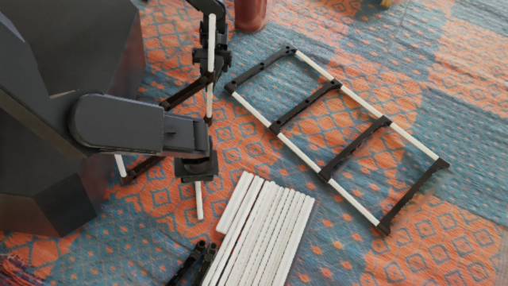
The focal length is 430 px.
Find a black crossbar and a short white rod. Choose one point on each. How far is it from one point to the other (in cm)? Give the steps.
Black crossbar: at (209, 253), depth ≈ 99.7 cm
Short white rod: at (198, 191), depth ≈ 108.4 cm
Offset across the image ≈ 13.9 cm
Depth offset = 108.4 − 99.7 = 8.7 cm
Distance = √(offset across the image² + depth offset²) = √(13.9² + 8.7²) = 16.4 cm
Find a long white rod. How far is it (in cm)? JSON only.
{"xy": [251, 199], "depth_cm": 109.1}
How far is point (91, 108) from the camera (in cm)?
64.0
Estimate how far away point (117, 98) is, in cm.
67.7
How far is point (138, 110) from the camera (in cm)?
70.5
